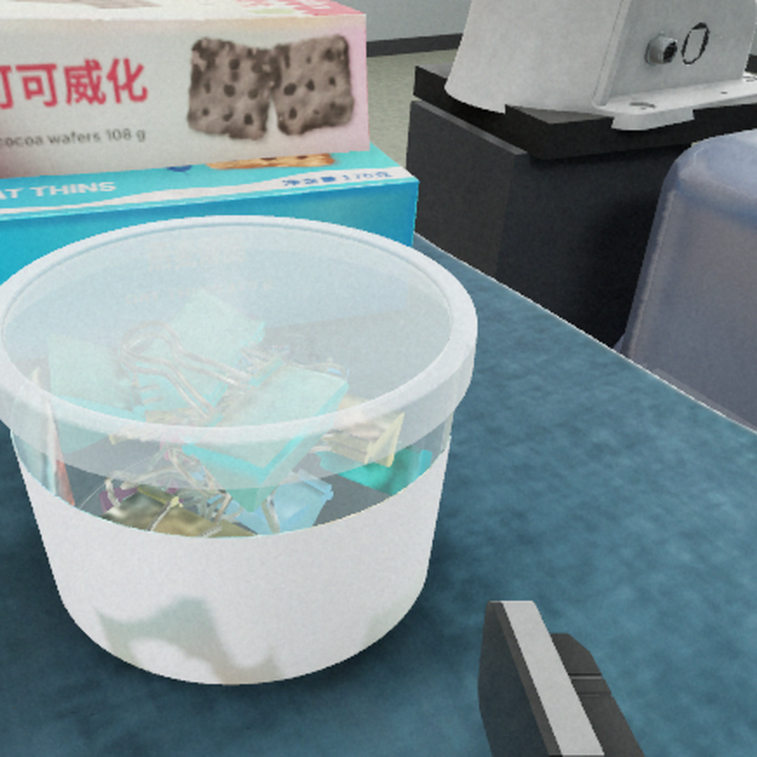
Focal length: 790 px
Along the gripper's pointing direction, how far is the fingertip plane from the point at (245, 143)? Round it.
About 20 cm.
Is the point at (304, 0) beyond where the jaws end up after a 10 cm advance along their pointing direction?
Yes.
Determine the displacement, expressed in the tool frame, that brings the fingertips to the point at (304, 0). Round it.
Right by 1 cm / up by 12 cm / forward by 24 cm.
